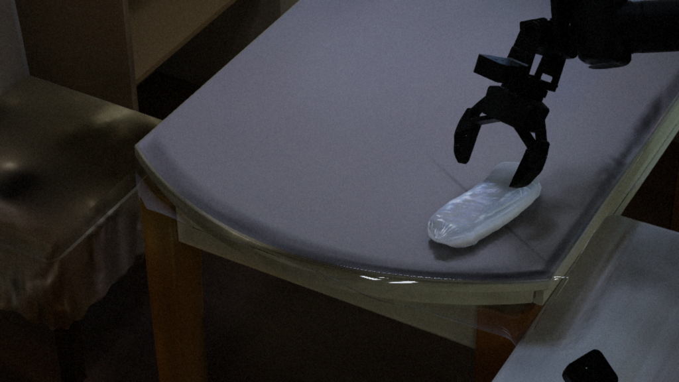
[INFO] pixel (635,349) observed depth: 2.43 metres
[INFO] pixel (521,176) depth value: 2.45 metres
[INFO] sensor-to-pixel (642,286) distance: 2.54 metres
